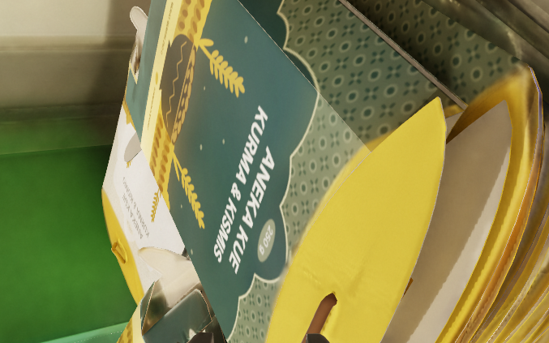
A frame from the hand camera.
what depth is the surface at <428, 34> at
Give it in inches. Round it. Just the number.
7
Estimate how far from the lens the surface at <471, 109> is. Give it in inches. Round it. Just the number.
6
Can you tell how far the surface at <384, 139> is from the camera, in inches? Round it. Just the number.
6
What's the depth of the surface at <504, 60> in this frame, in inches? Round it. Just the number.
6
